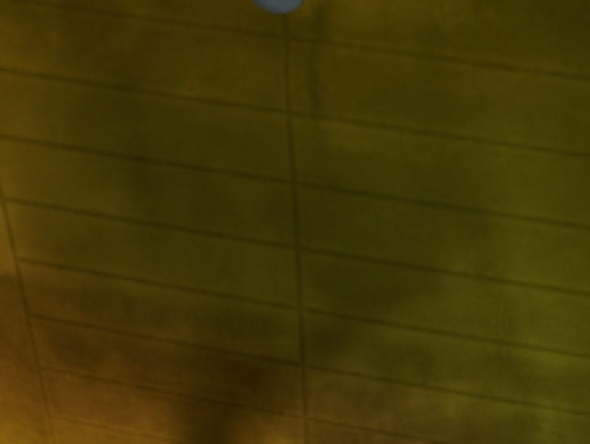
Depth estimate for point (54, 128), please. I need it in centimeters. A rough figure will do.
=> 12 cm
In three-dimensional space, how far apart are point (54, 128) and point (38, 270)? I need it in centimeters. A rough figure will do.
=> 2 cm
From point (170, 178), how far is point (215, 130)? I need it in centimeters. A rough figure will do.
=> 1 cm
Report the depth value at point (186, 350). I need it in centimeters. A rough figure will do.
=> 13 cm
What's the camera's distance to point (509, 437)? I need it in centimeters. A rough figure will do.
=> 12 cm
